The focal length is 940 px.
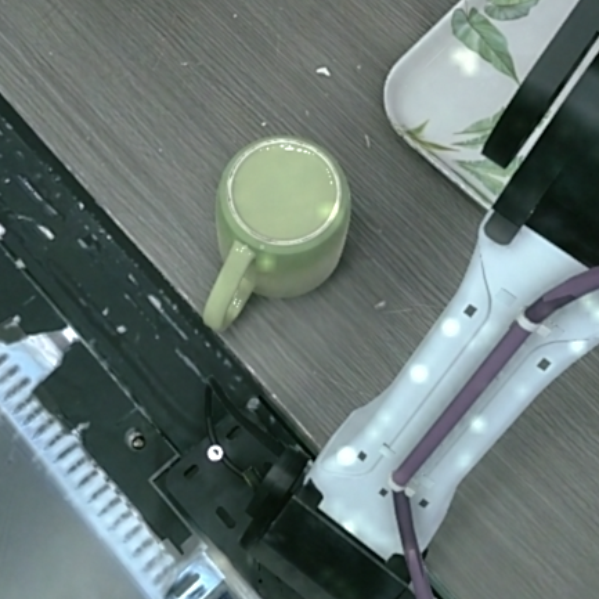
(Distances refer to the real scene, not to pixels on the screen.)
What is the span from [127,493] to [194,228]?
7.17 inches

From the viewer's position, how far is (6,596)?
589mm

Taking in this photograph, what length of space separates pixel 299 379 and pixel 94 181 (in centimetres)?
20.2

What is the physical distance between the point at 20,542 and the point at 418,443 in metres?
0.314

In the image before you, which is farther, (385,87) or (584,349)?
(385,87)

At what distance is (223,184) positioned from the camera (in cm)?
57.8

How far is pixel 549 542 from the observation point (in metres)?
0.614

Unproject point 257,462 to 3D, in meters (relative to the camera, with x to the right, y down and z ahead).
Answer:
(-0.026, 0.102, 0.606)

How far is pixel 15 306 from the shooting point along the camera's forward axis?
0.634m

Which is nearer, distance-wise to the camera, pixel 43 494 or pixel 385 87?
pixel 43 494

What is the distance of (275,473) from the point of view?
1.597ft

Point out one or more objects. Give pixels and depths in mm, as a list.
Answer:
- light green mug (295, 217): 574 mm

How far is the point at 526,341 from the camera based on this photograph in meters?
0.347

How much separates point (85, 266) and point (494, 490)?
311mm

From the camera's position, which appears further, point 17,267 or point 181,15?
point 181,15

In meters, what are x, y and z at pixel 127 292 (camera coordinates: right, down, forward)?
(-0.116, -0.005, 0.644)

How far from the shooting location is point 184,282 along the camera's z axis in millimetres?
650

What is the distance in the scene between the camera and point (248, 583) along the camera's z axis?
1.974ft
